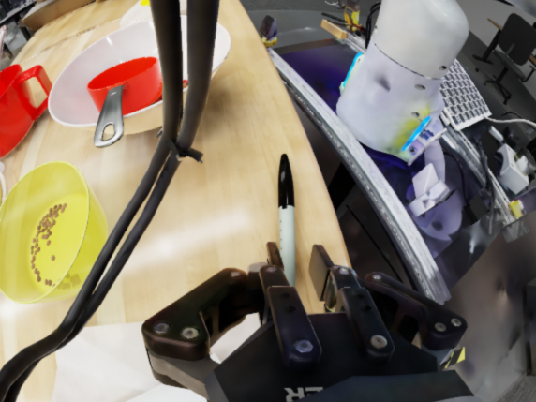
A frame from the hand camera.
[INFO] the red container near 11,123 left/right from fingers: 32.4 centimeters to the left.
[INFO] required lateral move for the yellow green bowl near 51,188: Left.
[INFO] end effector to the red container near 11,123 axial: 7.0 centimeters.
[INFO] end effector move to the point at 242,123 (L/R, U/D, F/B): 3.9 centimeters to the left, 9.4 centimeters up, 10.1 centimeters forward.
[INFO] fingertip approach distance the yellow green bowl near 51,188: 3.2 centimeters.
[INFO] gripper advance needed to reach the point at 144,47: 12.2 centimeters.
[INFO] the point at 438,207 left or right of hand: Right.
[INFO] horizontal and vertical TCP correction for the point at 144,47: 15.1 centimeters to the left, 19.5 centimeters up.
